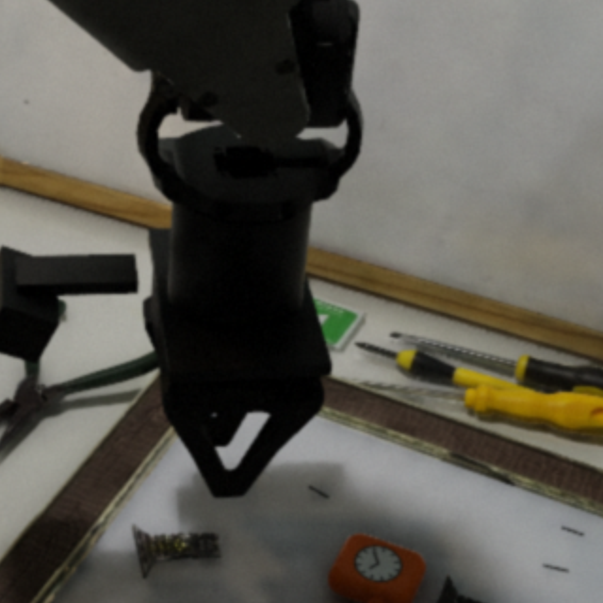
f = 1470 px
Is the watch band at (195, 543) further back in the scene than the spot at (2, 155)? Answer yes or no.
No
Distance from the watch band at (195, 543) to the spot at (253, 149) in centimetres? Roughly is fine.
20cm
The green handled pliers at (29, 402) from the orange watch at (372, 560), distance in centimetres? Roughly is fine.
20cm
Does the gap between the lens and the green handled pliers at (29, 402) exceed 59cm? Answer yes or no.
Yes
